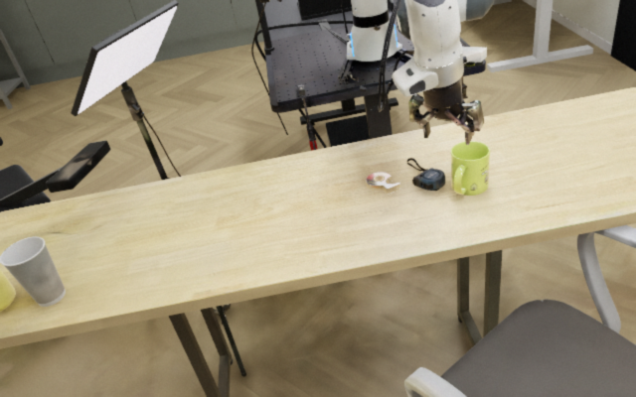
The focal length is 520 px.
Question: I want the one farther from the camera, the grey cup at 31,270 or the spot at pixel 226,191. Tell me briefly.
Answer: The spot at pixel 226,191, I'd say.

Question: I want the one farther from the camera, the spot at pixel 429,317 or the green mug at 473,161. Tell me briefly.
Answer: The spot at pixel 429,317, I'd say.

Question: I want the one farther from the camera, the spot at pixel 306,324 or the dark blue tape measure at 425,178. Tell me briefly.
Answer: The spot at pixel 306,324, I'd say.

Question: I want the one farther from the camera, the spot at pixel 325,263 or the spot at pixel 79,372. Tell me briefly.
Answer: The spot at pixel 79,372, I'd say.

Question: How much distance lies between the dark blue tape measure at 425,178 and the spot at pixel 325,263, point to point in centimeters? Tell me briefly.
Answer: Around 32.9 centimeters.

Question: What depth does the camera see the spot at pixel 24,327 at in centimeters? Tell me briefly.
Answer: It's about 107.8 centimeters away.

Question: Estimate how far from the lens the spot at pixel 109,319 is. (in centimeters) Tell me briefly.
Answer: 106.6 centimeters or so.

